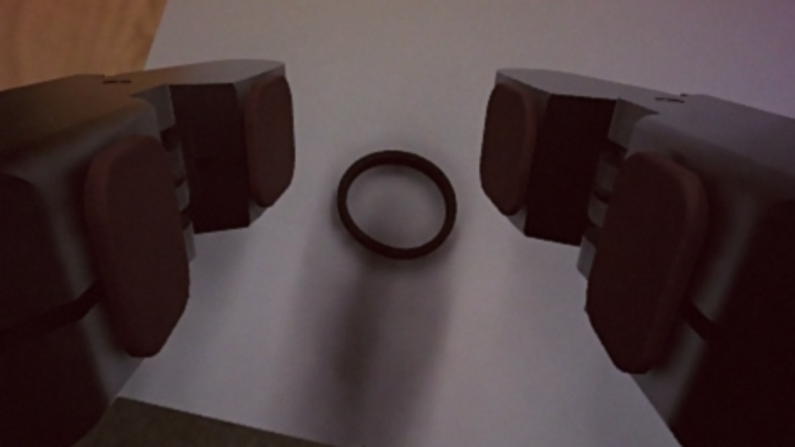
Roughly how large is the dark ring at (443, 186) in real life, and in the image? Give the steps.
True size ≈ 4.6 cm
Opposite edges: (342, 177), (450, 231)
Size in the image = sqrt((450 - 342)^2 + (231 - 177)^2) = 121 px
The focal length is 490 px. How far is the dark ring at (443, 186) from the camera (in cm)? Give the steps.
Distance from the camera = focal length * true size / size in the image = 490 * 4.6 / 121 = 18.6 cm
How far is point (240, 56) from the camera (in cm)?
20.7
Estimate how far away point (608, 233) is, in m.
0.077
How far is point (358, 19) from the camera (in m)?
0.211
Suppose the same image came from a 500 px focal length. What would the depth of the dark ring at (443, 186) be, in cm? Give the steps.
Distance from the camera = focal length * true size / size in the image = 500 * 4.6 / 121 = 19.0 cm
